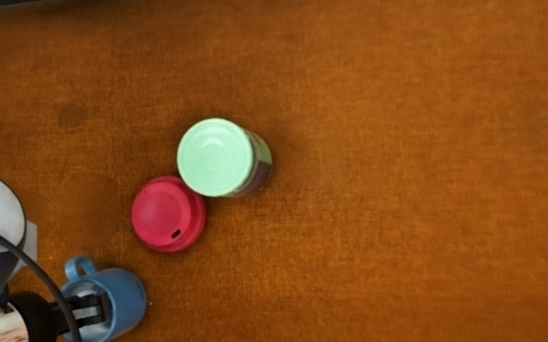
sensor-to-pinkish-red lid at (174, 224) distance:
79.9 centimeters
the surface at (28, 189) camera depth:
89.4 centimeters
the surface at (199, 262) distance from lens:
81.9 centimeters
